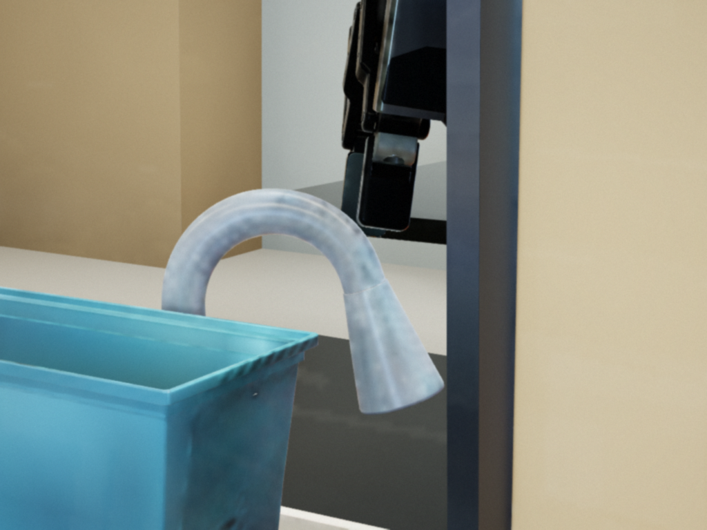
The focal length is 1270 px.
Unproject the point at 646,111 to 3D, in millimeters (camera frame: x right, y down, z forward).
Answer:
(91, -48, 394)

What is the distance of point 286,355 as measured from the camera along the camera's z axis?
0.478m

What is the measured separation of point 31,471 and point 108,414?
48mm

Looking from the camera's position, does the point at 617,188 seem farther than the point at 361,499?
No

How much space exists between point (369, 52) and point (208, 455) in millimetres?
183

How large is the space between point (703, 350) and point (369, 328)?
0.177 metres

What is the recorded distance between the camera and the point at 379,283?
1.789 ft

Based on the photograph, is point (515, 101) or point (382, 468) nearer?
point (515, 101)

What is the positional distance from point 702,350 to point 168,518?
0.616 feet

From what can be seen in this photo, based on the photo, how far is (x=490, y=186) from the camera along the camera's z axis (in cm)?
40.4

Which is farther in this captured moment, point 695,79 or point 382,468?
point 382,468

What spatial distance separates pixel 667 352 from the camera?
1.328ft

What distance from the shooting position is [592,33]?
398 millimetres

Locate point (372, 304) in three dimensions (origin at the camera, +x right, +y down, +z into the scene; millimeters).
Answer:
(8, 17, 542)

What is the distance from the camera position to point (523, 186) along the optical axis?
419 millimetres

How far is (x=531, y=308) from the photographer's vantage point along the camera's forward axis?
425 millimetres

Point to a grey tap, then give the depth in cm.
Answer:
(386, 348), 54.1 cm

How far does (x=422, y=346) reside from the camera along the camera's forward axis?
55.3 centimetres
